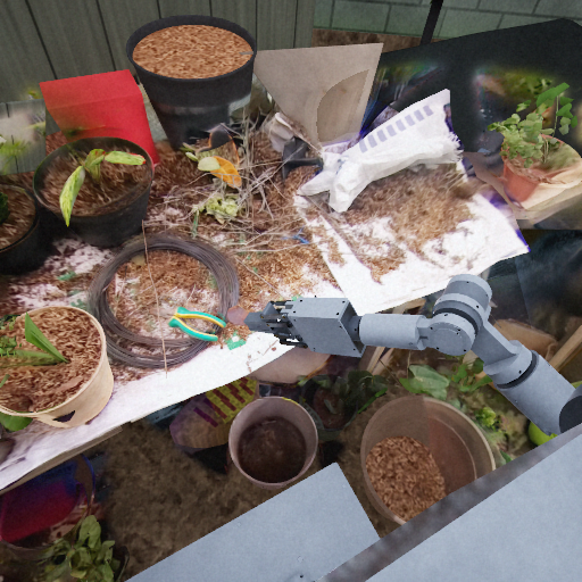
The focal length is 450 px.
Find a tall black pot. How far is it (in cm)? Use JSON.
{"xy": [204, 84], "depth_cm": 100.1}
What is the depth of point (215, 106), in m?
1.056
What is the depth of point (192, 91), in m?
1.010
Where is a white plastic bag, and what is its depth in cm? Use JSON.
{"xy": [410, 140], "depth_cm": 110.4}
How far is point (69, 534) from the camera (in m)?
1.290
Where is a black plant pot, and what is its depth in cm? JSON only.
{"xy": [90, 199], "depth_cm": 91.8}
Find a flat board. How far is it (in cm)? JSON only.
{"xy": [326, 83], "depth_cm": 116.6}
